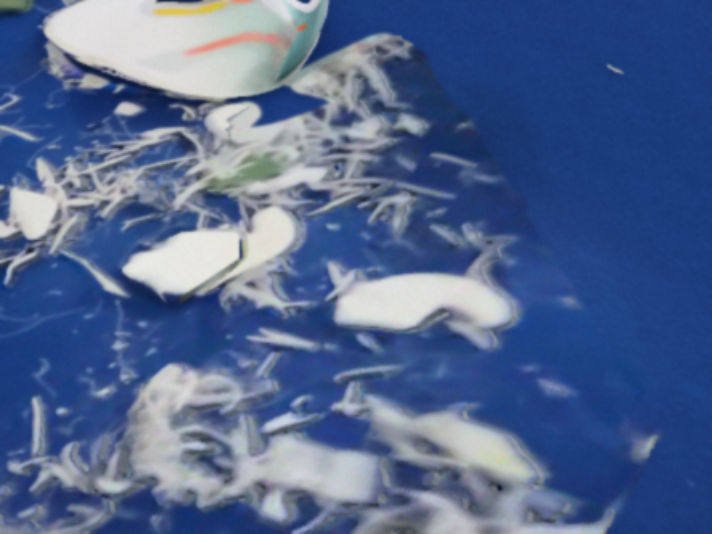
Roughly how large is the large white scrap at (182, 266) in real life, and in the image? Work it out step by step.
True size: about 10.0 cm
Opposite edges: (138, 286), (239, 242)
Size in pixels = sqrt((239 - 138)^2 + (286 - 242)^2) = 110 px
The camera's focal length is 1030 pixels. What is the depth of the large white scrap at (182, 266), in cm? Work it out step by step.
Distance = focal length * true size / size in pixels = 1030 * 10.0 / 110 = 93.6 cm
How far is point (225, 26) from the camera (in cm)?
107.1
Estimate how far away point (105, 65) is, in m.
1.060
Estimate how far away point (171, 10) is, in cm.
108.8
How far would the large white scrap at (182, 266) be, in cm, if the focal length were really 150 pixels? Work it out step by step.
Distance = focal length * true size / size in pixels = 150 * 10.0 / 110 = 13.6 cm
